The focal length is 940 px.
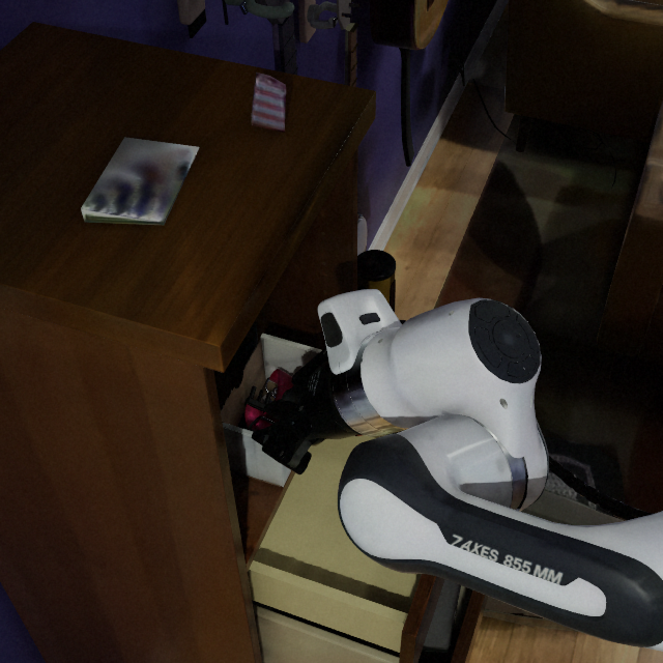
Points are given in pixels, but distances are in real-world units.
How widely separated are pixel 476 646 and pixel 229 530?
1.331m

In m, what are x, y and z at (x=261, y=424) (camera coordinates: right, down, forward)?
(-0.080, 0.106, 1.078)

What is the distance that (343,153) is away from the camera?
89.8 centimetres

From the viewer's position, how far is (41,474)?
1.001 meters

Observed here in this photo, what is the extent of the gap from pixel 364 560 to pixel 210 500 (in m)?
0.301

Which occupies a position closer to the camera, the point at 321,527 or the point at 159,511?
the point at 159,511

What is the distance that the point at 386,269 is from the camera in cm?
143.3

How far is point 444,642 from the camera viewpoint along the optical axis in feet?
3.829

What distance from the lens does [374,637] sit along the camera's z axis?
1.062m

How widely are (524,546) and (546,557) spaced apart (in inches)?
0.63

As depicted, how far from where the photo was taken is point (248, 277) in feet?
2.530

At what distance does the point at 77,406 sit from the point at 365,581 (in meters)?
0.433

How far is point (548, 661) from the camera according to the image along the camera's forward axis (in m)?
2.067

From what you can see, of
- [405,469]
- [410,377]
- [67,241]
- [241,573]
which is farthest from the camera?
[241,573]

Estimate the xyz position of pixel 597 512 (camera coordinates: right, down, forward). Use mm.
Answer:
(632, 430, 2244)

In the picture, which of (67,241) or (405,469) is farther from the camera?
(67,241)

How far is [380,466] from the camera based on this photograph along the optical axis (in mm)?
676
